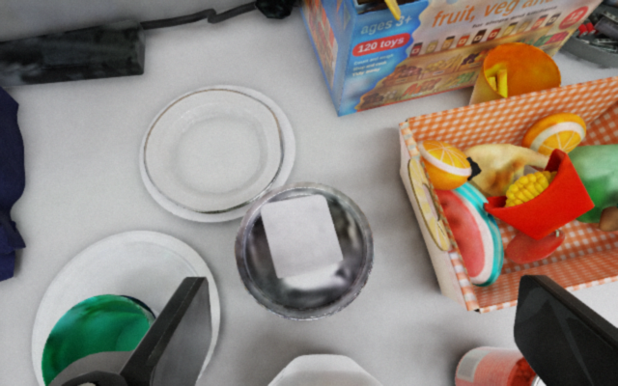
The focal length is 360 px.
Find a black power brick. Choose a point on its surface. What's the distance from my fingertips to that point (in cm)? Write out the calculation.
Where the fingertips would meet: pixel (356, 284), depth ~ 11.4 cm
Black power brick: pixel (122, 55), depth ~ 44.3 cm
Forward = object depth - fingertip depth = 44.3 - 11.4 = 32.9 cm
Right of the fingertips ~ -24.5 cm
Down from the fingertips ~ -19.8 cm
Total distance = sqrt(forward**2 + right**2 + down**2) = sqrt(32.9**2 + (-24.5)**2 + (-19.8)**2) = 45.5 cm
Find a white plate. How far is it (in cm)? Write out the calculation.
Position in the image: (201, 151)
Edge pixels: (144, 151), (282, 151)
Apparent size = 282 - 144 = 138 px
Physical size ~ 15.7 cm
Depth = focal length * physical size / apparent size = 360 * 15.7 / 138 = 41.0 cm
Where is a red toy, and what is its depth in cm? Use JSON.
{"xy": [530, 213], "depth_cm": 33.6}
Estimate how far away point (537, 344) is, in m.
0.090
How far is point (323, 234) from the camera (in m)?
0.232
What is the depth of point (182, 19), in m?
0.481
